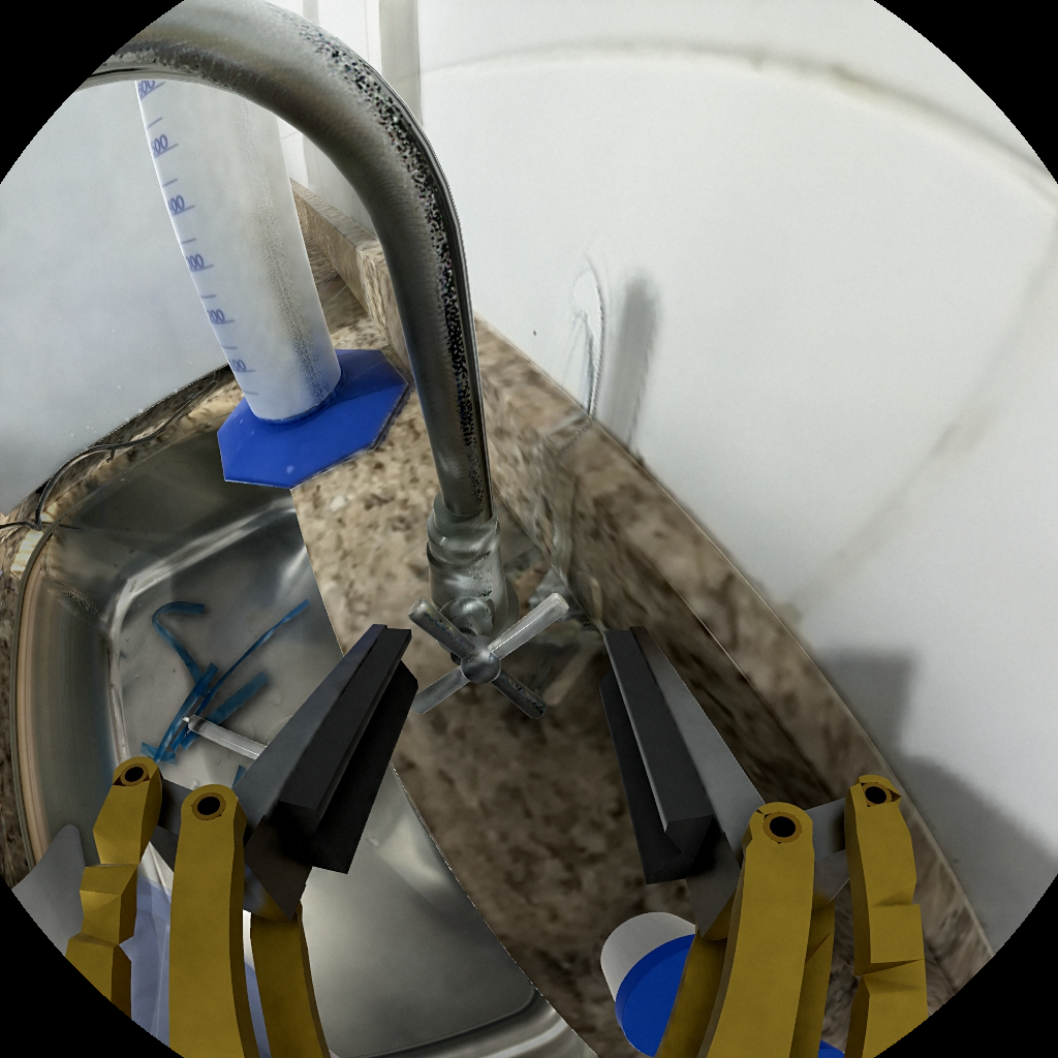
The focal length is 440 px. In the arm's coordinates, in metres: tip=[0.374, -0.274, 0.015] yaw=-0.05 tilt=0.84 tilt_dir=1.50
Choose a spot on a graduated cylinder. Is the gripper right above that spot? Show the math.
Graduated cylinder: pixel (278, 344)
Spot straight below the gripper: (511, 699)
Gap right in the image ≈ -0.134 m
Gap up in the image ≈ 0.161 m
Image right, in the arm's axes = (cos(yaw), sin(yaw)) = (cos(-0.05), sin(-0.05)) = (0.999, -0.050)
Image up, in the arm's axes = (-sin(yaw), cos(yaw)) = (0.050, 0.999)
Move = gap right × image right + gap up × image up = -0.134 × (0.999, -0.050) + 0.161 × (0.050, 0.999) = (-0.126, 0.168) m
Target = tip + move = (0.374, -0.274) + (-0.126, 0.168) = (0.248, -0.106) m
Distance to move = √((-0.126)² + 0.168²) = 0.210 m
Lined up (within 0.02 m)? 0.210 ≥ 0.02, so no
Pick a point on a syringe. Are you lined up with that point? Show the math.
Syringe: pixel (219, 732)
Spot straight below the gripper: (511, 699)
Gap right in the image ≈ -0.251 m
Gap up in the image ≈ -0.024 m
Image right, in the arm's axes = (cos(yaw), sin(yaw)) = (cos(-0.05), sin(-0.05)) = (0.999, -0.050)
Image up, in the arm's axes = (-sin(yaw), cos(yaw)) = (0.050, 0.999)
Move = gap right × image right + gap up × image up = -0.251 × (0.999, -0.050) + (-0.024) × (0.050, 0.999) = (-0.252, -0.011) m
Target = tip + move = (0.374, -0.274) + (-0.252, -0.011) = (0.122, -0.285) m
Distance to move = √((-0.252)² + (-0.011)²) = 0.252 m
Lined up (within 0.02 m)? 0.252 ≥ 0.02, so no
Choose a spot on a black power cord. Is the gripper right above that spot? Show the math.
Black power cord: pixel (105, 447)
Spot straight below the gripper: (511, 699)
Gap right in the image ≈ -0.349 m
Gap up in the image ≈ 0.154 m
Image right, in the arm's axes = (cos(yaw), sin(yaw)) = (cos(-0.05), sin(-0.05)) = (0.999, -0.050)
Image up, in the arm's axes = (-sin(yaw), cos(yaw)) = (0.050, 0.999)
Move = gap right × image right + gap up × image up = -0.349 × (0.999, -0.050) + 0.154 × (0.050, 0.999) = (-0.341, 0.171) m
Target = tip + move = (0.374, -0.274) + (-0.341, 0.171) = (0.033, -0.103) m
Distance to move = √((-0.341)² + 0.171²) = 0.381 m
Lined up (within 0.02 m)? 0.381 ≥ 0.02, so no
